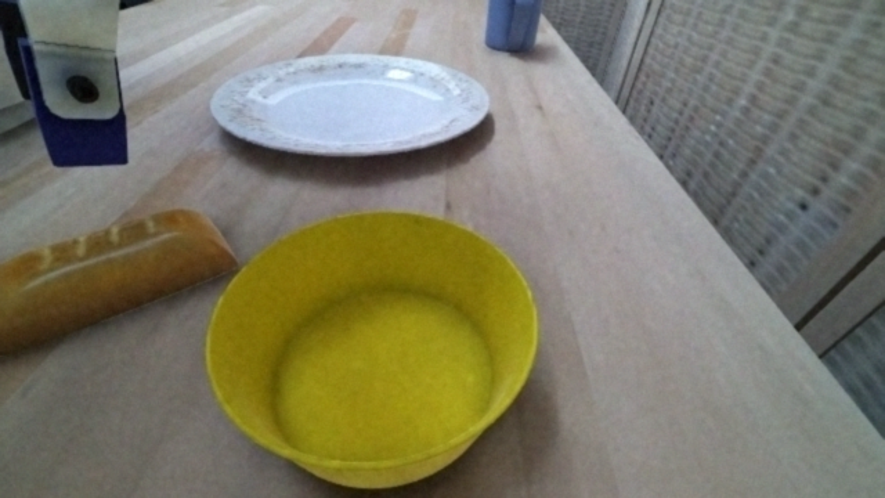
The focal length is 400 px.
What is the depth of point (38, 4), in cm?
9.5
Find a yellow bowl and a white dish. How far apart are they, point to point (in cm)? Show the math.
Yellow bowl: at (362, 378), depth: about 17.0 cm
White dish: at (284, 115), depth: about 36.8 cm
Difference in the image plane: about 21.1 cm
Depth difference = 36.8 - 17.0 = 19.8 cm
Straight-line distance = sqrt(difference in the image plane^2 + depth difference^2) = sqrt(21.1^2 + 19.8^2) = 28.9 cm
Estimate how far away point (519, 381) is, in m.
0.13
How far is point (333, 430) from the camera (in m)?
0.15
